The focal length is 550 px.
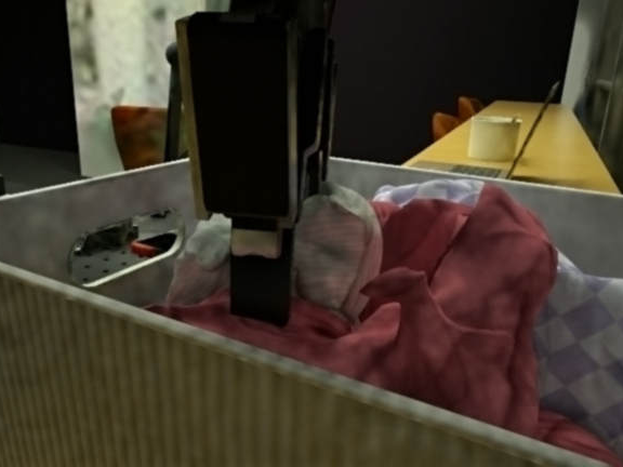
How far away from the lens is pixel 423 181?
406 millimetres

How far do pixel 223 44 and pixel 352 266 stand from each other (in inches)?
4.52

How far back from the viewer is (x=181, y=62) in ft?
0.48

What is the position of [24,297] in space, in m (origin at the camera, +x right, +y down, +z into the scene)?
(-0.105, 0.023, 0.197)

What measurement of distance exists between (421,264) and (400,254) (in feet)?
0.04

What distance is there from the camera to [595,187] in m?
1.16

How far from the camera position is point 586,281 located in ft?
0.85

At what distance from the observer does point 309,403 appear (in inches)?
5.69

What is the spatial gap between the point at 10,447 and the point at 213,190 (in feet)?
0.55

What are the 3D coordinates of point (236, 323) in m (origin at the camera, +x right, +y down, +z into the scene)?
(-0.027, 0.032, 0.197)

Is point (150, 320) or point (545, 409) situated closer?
point (150, 320)

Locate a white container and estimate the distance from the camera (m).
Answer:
(501, 147), 1.400 m

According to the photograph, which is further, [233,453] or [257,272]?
[257,272]

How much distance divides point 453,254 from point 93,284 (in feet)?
0.78

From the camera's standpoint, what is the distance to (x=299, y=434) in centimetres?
15.0

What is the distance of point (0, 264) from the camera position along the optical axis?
0.649ft

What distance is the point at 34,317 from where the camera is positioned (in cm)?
19.7

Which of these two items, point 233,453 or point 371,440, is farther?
point 233,453
